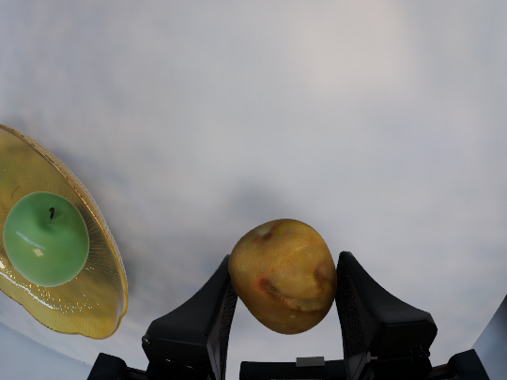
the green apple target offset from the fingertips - Left: 18 centimeters / up: 1 centimeter / forward: 1 centimeter
